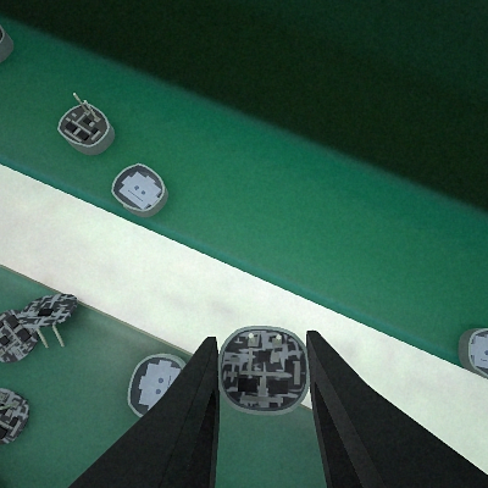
How far in front of the tool tip does the grey housing near (475, 343) sit along the approach axis, ignoring sideways offset? (in inches) 2.0in
What's the lateral misalignment of the grey housing near (475, 343) relative to the jaws? (in inches) right: 4.5in
